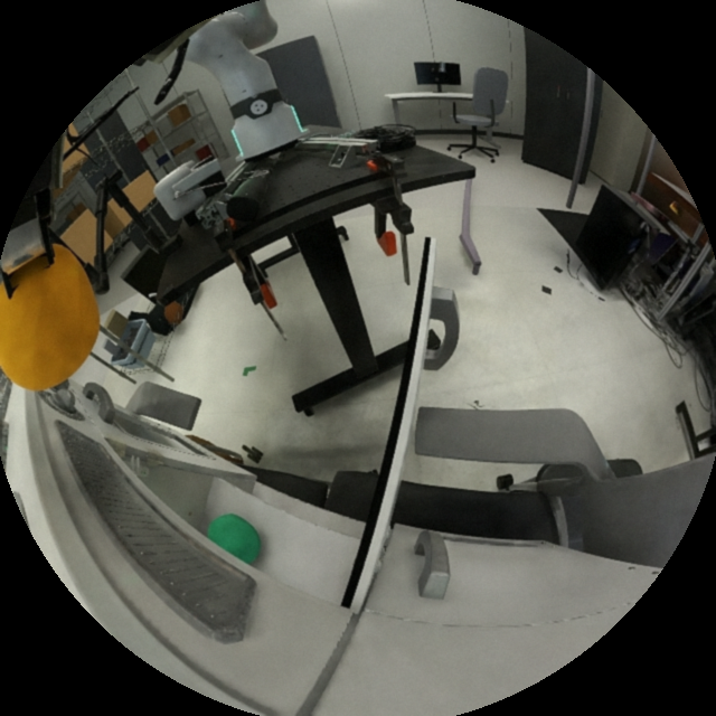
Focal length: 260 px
If I'm looking through this camera, how far away is the cabinet door seen at <406, 581>, in cm?
11.5 cm.
Quick one: depth of the black cylinder seen at <237, 209>, in cm?
30.5 cm.
The surface at <149, 278>: less than 220 cm from camera? Yes or no?
Yes.
Is the surface at <323, 358> more than 200 cm from where the picture was taken? Yes or no?
No.
Okay, the surface at <394, 369> versus the surface at <398, 266>: which one's closer to the camera?
The surface at <394, 369>.
What is the true 3D distance from the surface at <323, 358> to the cabinet door seen at <406, 581>, in cm?
101.9 cm.
Relative to the camera, is the surface at <363, 303> nearer than the surface at <451, 226>? Yes or no?
Yes.
